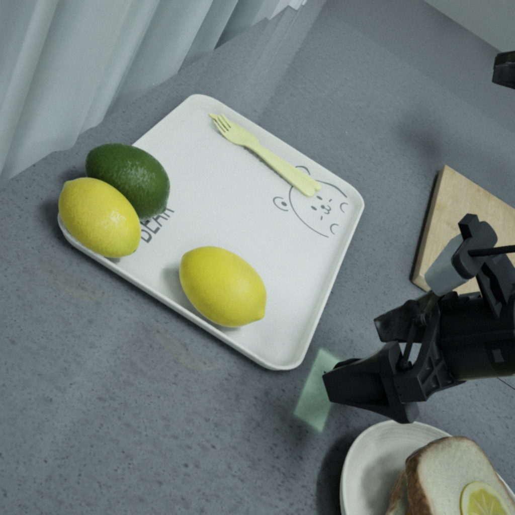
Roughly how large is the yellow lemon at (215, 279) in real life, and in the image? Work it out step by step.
True size ≈ 8.8 cm
Edges: (187, 251), (256, 320)
Size in pixels = √((256 − 187)² + (320 − 251)²) = 98 px
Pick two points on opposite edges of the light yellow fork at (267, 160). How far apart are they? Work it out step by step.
True size ≈ 15.5 cm
Edges: (214, 118), (312, 196)
Size in pixels = √((312 − 214)² + (196 − 118)²) = 125 px
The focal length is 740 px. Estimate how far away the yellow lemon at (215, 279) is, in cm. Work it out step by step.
Depth = focal length × true size / size in pixels = 740 × 8.8 / 98 = 66.4 cm
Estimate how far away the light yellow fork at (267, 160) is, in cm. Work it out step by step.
Depth = focal length × true size / size in pixels = 740 × 15.5 / 125 = 91.8 cm
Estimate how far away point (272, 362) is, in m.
0.671
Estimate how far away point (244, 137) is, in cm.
92.0
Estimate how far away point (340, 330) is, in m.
0.756
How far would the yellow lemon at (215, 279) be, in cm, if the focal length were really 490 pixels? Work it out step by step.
Depth = focal length × true size / size in pixels = 490 × 8.8 / 98 = 44.0 cm
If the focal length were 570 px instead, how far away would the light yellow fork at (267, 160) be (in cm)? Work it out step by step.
Depth = focal length × true size / size in pixels = 570 × 15.5 / 125 = 70.7 cm
